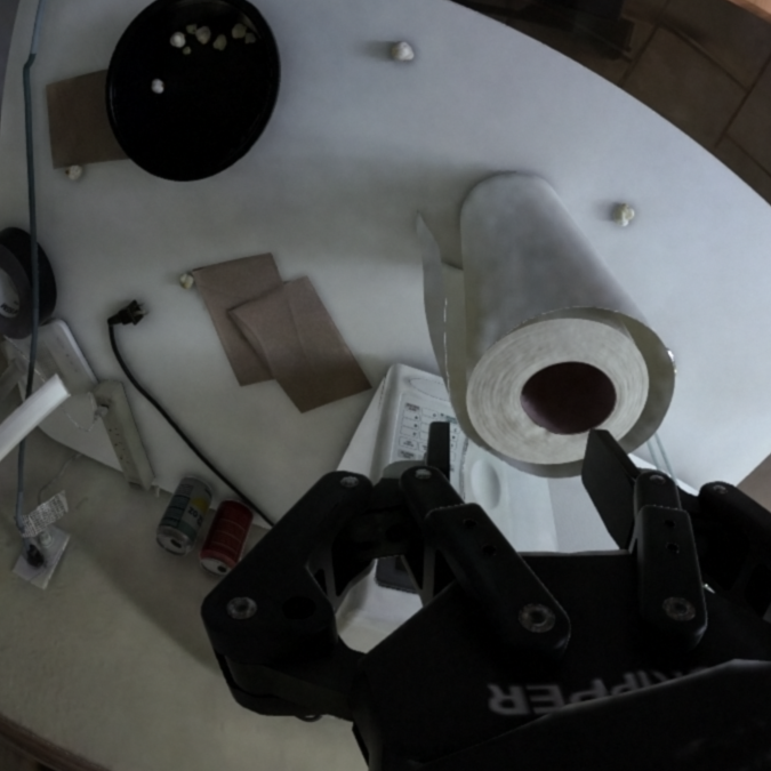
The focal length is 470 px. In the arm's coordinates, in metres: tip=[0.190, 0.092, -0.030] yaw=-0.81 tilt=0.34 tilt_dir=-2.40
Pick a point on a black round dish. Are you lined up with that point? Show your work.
Black round dish: pixel (222, 105)
Going straight down, the gripper lands at: (507, 380)
Offset right in the picture ≈ -0.252 m
Offset up in the picture ≈ 0.106 m
Picture right, in the arm's axes = (cos(yaw), sin(yaw)) = (cos(-0.81), sin(-0.81)) = (0.689, -0.724)
Picture up, in the arm's axes = (-sin(yaw), cos(yaw)) = (0.724, 0.689)
Move = offset right × picture right + offset up × picture up = -0.252 × (0.689, -0.724) + 0.106 × (0.724, 0.689) = (-0.097, 0.255) m
Goal = tip + move = (0.190, 0.092) + (-0.097, 0.255) = (0.093, 0.347) m
Distance to move = √((-0.097)² + 0.255²) = 0.273 m
Lined up (within 0.02 m)? 0.273 ≥ 0.02, so no
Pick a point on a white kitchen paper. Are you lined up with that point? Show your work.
White kitchen paper: pixel (535, 338)
Going straight down, the gripper lands at: (507, 380)
Offset right in the picture ≈ 0.009 m
Offset up in the picture ≈ 0.021 m
Picture right, in the arm's axes = (cos(yaw), sin(yaw)) = (cos(-0.81), sin(-0.81)) = (0.689, -0.724)
Picture up, in the arm's axes = (-sin(yaw), cos(yaw)) = (0.724, 0.689)
Move = offset right × picture right + offset up × picture up = 0.009 × (0.689, -0.724) + 0.021 × (0.724, 0.689) = (0.021, 0.008) m
Goal = tip + move = (0.190, 0.092) + (0.021, 0.008) = (0.211, 0.100) m
Distance to move = √(0.021² + 0.008²) = 0.022 m
Lined up (within 0.02 m)? 0.022 ≥ 0.02, so no
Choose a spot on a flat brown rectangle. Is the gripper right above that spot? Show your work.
Flat brown rectangle: pixel (298, 366)
Going straight down, the gripper lands at: (507, 380)
Offset right in the picture ≈ -0.198 m
Offset up in the picture ≈ -0.198 m (measured parallel to the ground, though from here the point appears above the landing spot)
Picture right, in the arm's axes = (cos(yaw), sin(yaw)) = (cos(-0.81), sin(-0.81)) = (0.689, -0.724)
Picture up, in the arm's axes = (-sin(yaw), cos(yaw)) = (0.724, 0.689)
Move = offset right × picture right + offset up × picture up = -0.198 × (0.689, -0.724) + (-0.198) × (0.724, 0.689) = (-0.280, 0.007) m
Goal = tip + move = (0.190, 0.092) + (-0.280, 0.007) = (-0.090, 0.099) m
Distance to move = √((-0.280)² + 0.007²) = 0.280 m
Lined up (within 0.02 m)? 0.280 ≥ 0.02, so no
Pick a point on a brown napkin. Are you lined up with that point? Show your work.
Brown napkin: pixel (216, 281)
Going straight down, the gripper lands at: (507, 380)
Offset right in the picture ≈ -0.284 m
Offset up in the picture ≈ -0.086 m (measured parallel to the ground, though from here the point appears above the landing spot)
Picture right, in the arm's axes = (cos(yaw), sin(yaw)) = (cos(-0.81), sin(-0.81)) = (0.689, -0.724)
Picture up, in the arm's axes = (-sin(yaw), cos(yaw)) = (0.724, 0.689)
Move = offset right × picture right + offset up × picture up = -0.284 × (0.689, -0.724) + (-0.086) × (0.724, 0.689) = (-0.258, 0.146) m
Goal = tip + move = (0.190, 0.092) + (-0.258, 0.146) = (-0.068, 0.238) m
Distance to move = √((-0.258)² + 0.146²) = 0.296 m
Lined up (within 0.02 m)? 0.296 ≥ 0.02, so no
